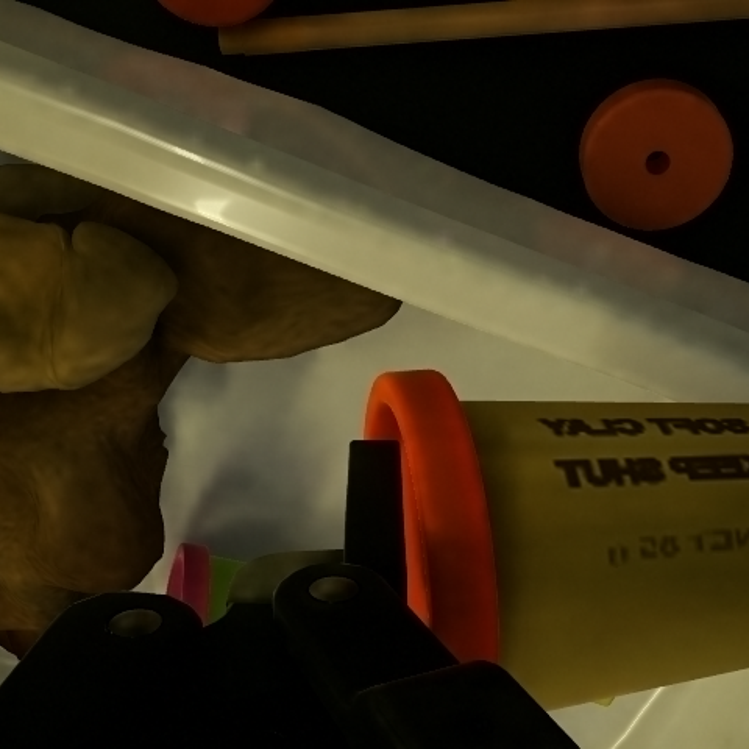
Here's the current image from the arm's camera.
Q1. how about the orange disc located at (698, 142), up or down from the tool axis in the gripper cam?
A1. Up.

Q2. Which way should the end effector shift to line up with the orange disc located at (698, 142), left or right?
A2. Right.

Q3. how much to move the arm left or right and up or down so it lines up with point (16, 35)
A3. 10.5cm to the left, 5.4cm up.

Q4. How far forward along the gripper's pointing direction does the orange disc located at (698, 142) sit relative to the gripper's fingertips?
A4. 14.4cm.

Q5. I'm aiming for point (445, 353): left or right from here?
A5. Left.

Q6. Along the line the hand is pointing, how far ahead of the fingertips does point (16, 35) lie?
A6. 11.0cm.

Q7. Could you estimate how far point (445, 353) is from the camera?
A7. 33.7cm.

